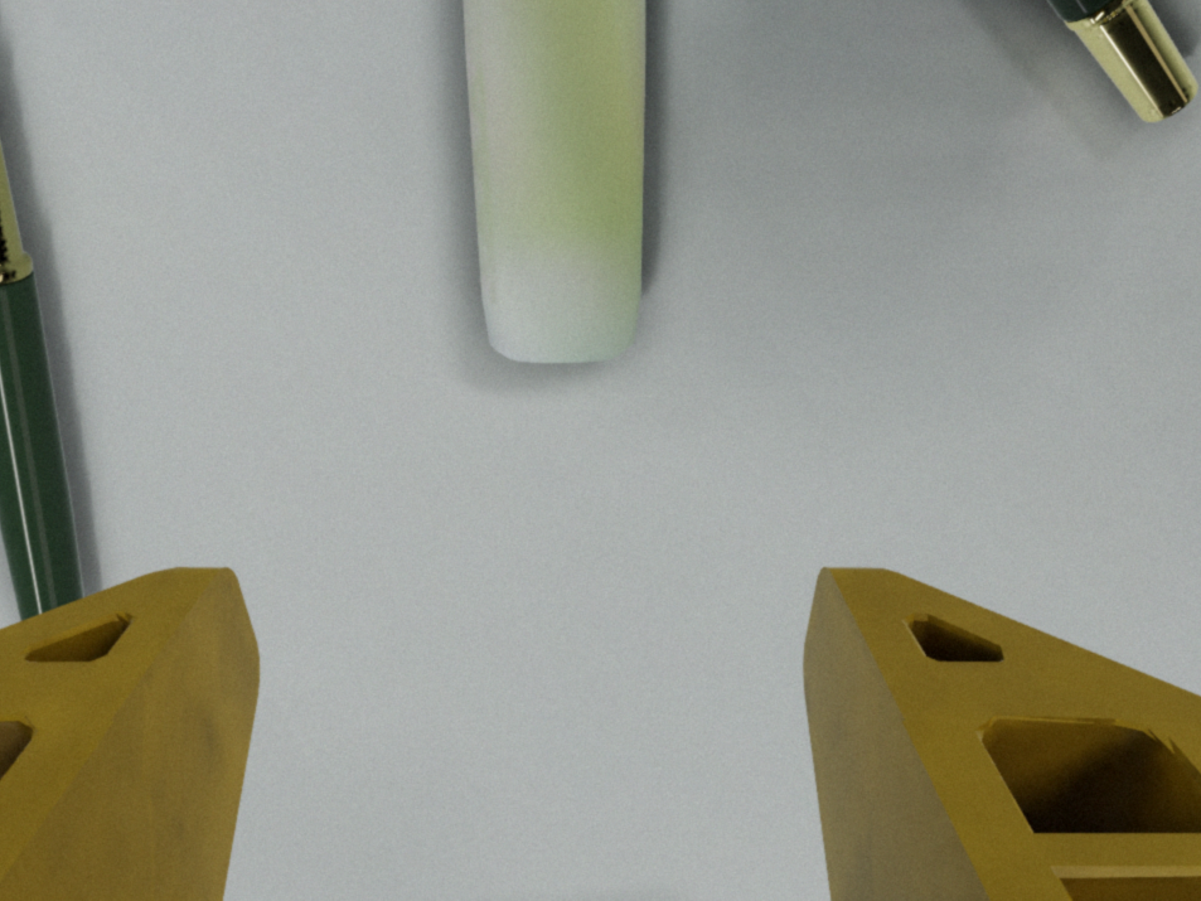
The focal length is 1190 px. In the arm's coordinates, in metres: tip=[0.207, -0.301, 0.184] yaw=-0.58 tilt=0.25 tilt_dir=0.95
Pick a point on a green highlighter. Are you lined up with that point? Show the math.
Green highlighter: pixel (585, 42)
Spot straight below the gripper: (550, 237)
Offset right in the image ≈ 0.005 m
Offset up in the image ≈ 0.029 m
Image right, in the arm's axes = (cos(yaw), sin(yaw)) = (cos(-0.58), sin(-0.58)) = (0.836, -0.548)
Image up, in the arm's axes = (-sin(yaw), cos(yaw)) = (0.548, 0.836)
Move = offset right × image right + offset up × image up = 0.005 × (0.836, -0.548) + 0.029 × (0.548, 0.836) = (0.020, 0.022) m
Goal = tip + move = (0.207, -0.301) + (0.020, 0.022) = (0.227, -0.279) m
Distance to move = √(0.020² + 0.022²) = 0.030 m
Lined up (within 0.02 m)? 0.030 ≥ 0.02, so no
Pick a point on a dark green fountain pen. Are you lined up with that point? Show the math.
Dark green fountain pen: pixel (1, 340)
Spot straight below the gripper: (550, 237)
Offset right in the image ≈ -0.085 m
Offset up in the image ≈ -0.018 m
Image right, in the arm's axes = (cos(yaw), sin(yaw)) = (cos(-0.58), sin(-0.58)) = (0.836, -0.548)
Image up, in the arm's axes = (-sin(yaw), cos(yaw)) = (0.548, 0.836)
Move = offset right × image right + offset up × image up = -0.085 × (0.836, -0.548) + (-0.018) × (0.548, 0.836) = (-0.081, 0.032) m
Goal = tip + move = (0.207, -0.301) + (-0.081, 0.032) = (0.126, -0.269) m
Distance to move = √((-0.081)² + 0.032²) = 0.087 m
Lined up (within 0.02 m)? 0.087 ≥ 0.02, so no
